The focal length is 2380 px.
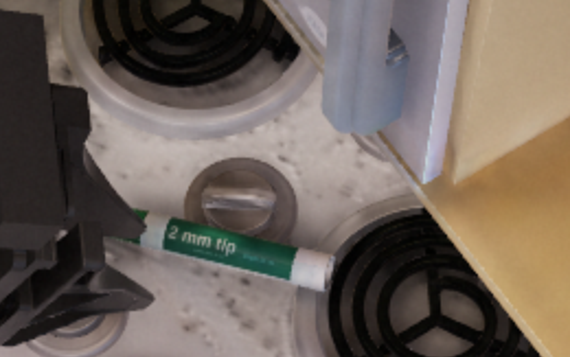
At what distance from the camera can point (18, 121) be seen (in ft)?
3.00

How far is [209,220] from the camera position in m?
1.13

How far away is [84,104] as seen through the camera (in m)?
0.99

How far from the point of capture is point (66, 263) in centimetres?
97.4

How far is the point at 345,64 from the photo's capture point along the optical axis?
80.5 centimetres

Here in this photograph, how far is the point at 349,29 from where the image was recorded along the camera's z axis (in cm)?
78.5

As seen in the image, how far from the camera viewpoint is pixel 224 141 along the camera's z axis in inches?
45.64

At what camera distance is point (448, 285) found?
1107 mm

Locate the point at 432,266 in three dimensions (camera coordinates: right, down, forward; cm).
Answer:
(6.9, 4.1, 111.3)

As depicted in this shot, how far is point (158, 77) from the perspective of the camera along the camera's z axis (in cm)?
115.3
